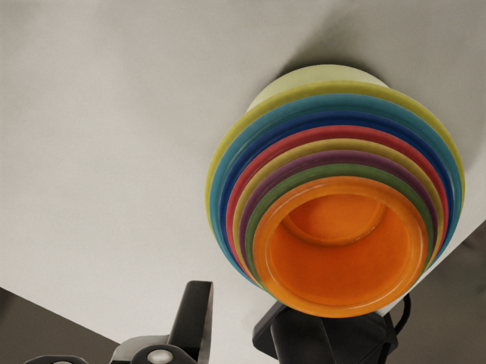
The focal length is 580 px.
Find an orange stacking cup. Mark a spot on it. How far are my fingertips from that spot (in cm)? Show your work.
Where the fingertips would meet: at (350, 301), depth ≈ 17.0 cm
Orange stacking cup: at (313, 231), depth ≈ 19.8 cm
Ahead = object depth - fingertip depth = 19.8 - 17.0 = 2.8 cm
Right of the fingertips ≈ -0.7 cm
Down from the fingertips ≈ -1.8 cm
Total distance = √(ahead² + right² + down²) = √(2.8² + (-0.7)² + (-1.8)²) = 3.4 cm
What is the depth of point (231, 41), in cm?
21.3
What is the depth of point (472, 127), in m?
0.23
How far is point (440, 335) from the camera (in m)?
1.10
